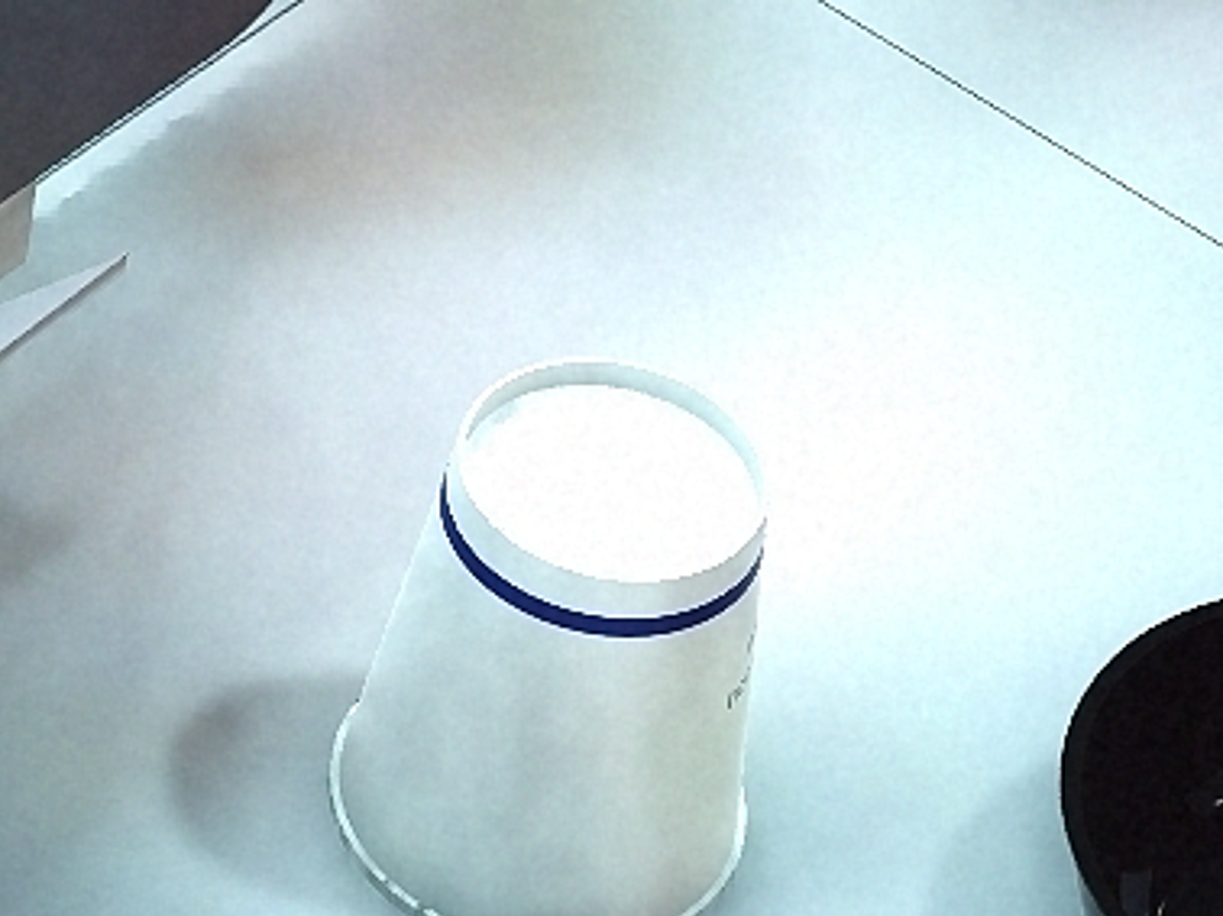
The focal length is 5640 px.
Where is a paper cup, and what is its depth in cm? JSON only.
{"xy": [629, 619], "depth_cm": 96.3}
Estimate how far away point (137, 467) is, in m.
1.083
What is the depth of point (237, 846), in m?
1.020
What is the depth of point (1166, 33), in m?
1.222
